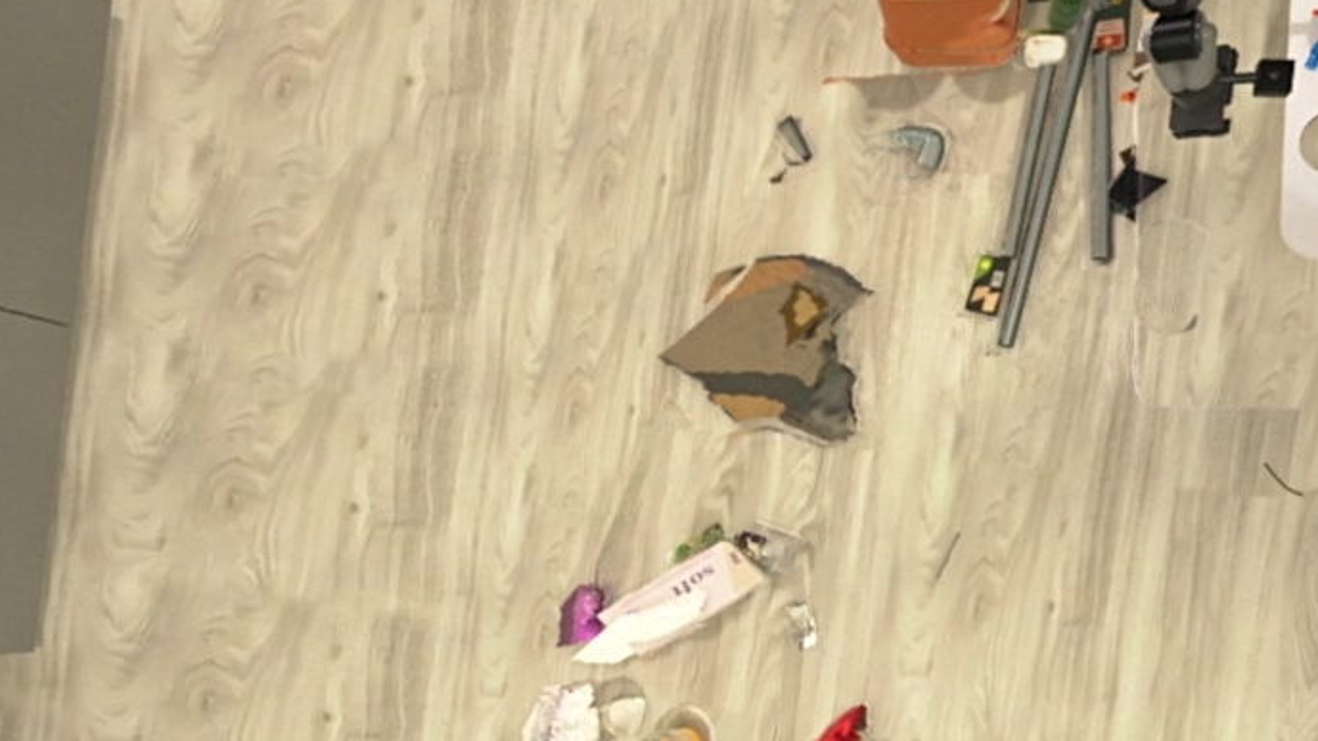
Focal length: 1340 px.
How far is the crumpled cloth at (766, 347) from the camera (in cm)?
236.1
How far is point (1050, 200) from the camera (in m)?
2.196
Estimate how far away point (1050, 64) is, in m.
2.191
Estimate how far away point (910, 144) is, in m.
2.271
